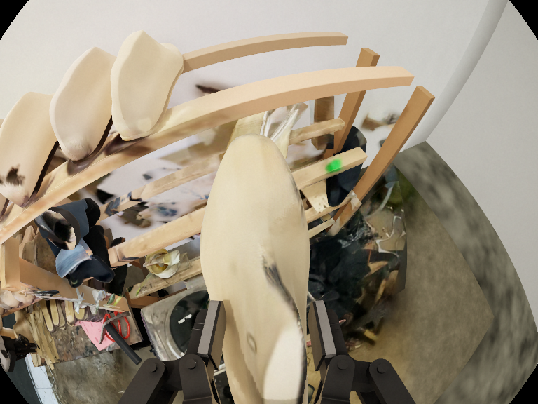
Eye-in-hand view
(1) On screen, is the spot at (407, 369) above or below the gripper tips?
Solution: below
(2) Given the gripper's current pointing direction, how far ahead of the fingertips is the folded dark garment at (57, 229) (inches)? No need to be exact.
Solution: 5 in
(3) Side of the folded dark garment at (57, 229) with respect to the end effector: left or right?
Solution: left
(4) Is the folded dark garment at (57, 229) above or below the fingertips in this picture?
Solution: above
